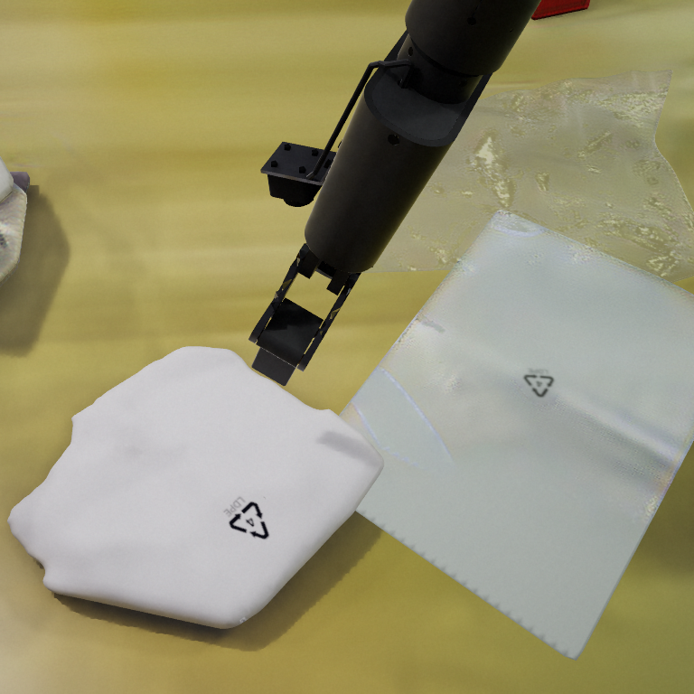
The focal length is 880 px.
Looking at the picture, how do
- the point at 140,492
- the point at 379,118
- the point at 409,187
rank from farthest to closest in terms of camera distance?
the point at 140,492
the point at 409,187
the point at 379,118

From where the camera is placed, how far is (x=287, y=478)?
1.724 ft

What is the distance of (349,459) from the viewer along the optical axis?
54.5 centimetres

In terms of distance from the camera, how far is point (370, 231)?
1.338 feet

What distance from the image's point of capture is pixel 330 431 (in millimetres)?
559

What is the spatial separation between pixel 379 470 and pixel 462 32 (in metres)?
0.285

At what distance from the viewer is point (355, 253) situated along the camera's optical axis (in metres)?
0.422

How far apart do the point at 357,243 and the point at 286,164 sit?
0.232 feet

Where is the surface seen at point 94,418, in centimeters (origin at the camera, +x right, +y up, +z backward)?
(-16.3, -4.6, -56.5)

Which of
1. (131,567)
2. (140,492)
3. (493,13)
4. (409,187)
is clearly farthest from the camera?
(140,492)

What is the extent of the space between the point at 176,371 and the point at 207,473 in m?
0.091

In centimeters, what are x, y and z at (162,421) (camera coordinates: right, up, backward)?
(-11.7, -4.7, -55.7)

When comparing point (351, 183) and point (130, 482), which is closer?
point (351, 183)

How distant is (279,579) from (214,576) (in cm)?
3.7

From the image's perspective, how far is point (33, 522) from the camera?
0.515 meters

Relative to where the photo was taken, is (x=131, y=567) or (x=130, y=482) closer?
(x=131, y=567)

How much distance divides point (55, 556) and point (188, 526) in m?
0.076

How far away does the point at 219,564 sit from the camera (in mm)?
499

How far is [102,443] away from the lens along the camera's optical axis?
55.1cm

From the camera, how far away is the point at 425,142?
0.363 meters

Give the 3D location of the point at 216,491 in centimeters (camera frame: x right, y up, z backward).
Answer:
(-7.8, -8.6, -52.3)

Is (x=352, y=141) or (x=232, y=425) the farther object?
(x=232, y=425)

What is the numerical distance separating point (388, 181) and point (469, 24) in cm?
7.2
